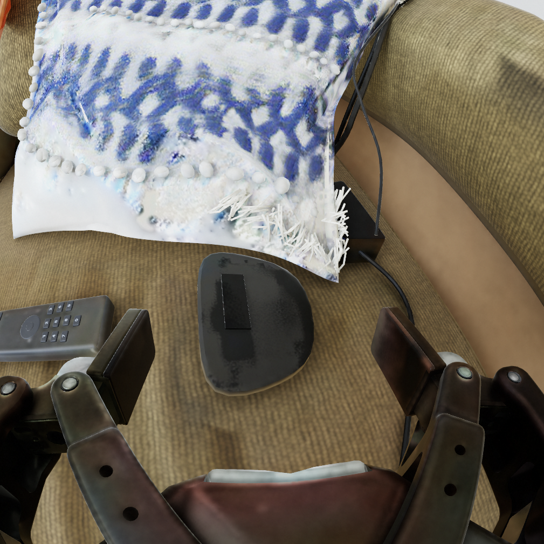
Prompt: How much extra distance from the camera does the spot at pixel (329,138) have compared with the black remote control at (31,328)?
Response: 63 mm

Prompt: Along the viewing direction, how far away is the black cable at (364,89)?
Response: 226 mm

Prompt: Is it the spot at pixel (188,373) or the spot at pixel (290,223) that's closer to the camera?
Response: the spot at pixel (188,373)

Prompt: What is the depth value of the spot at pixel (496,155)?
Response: 147 mm

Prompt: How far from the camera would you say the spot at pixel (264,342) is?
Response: 155 mm

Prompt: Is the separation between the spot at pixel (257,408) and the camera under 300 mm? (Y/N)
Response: Y

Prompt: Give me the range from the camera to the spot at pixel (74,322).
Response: 159 mm

